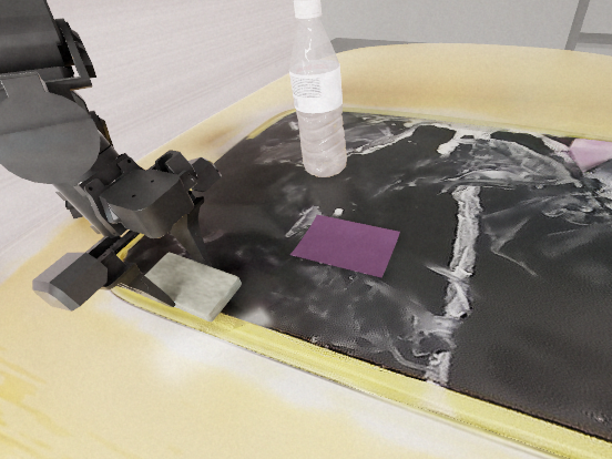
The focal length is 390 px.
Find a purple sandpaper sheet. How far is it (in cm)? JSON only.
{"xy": [337, 241], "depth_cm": 45.3}
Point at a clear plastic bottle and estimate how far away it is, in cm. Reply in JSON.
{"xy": [310, 57], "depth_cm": 45.9}
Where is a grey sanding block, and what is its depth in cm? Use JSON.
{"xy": [210, 297], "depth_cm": 38.9}
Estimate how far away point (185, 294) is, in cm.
39.6
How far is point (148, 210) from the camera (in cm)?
29.8
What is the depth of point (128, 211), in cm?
30.0
